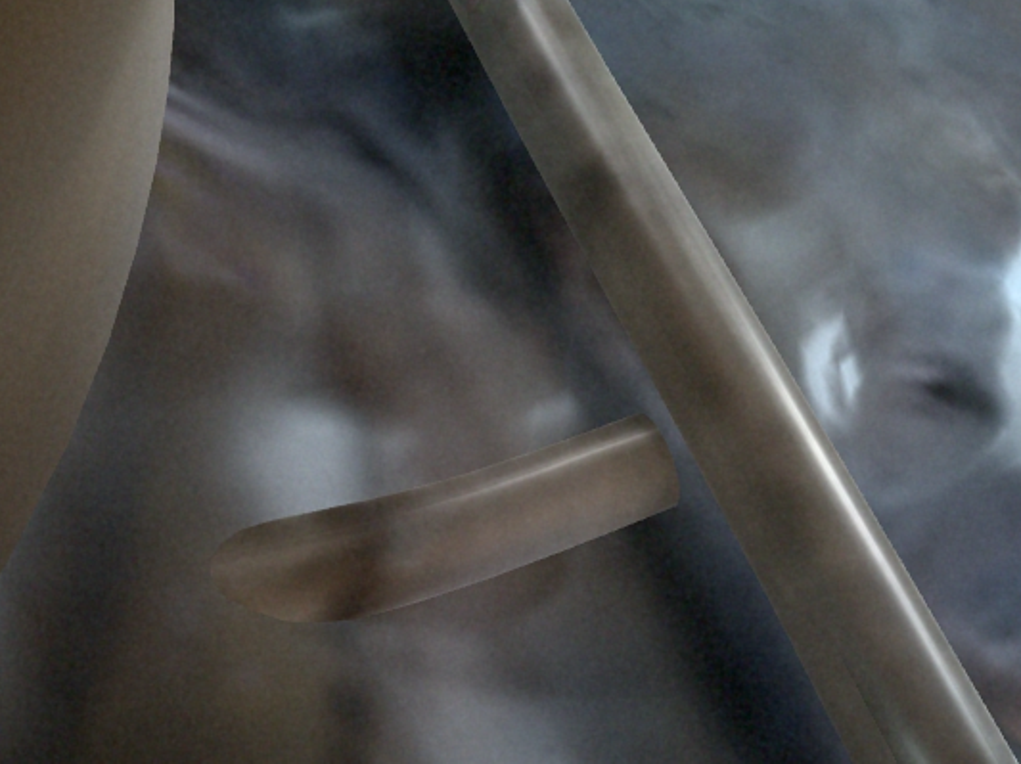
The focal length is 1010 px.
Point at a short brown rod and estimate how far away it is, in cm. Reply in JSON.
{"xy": [587, 470], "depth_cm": 33.2}
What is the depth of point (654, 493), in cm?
33.9
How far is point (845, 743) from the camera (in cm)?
28.7
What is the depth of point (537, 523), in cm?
32.4
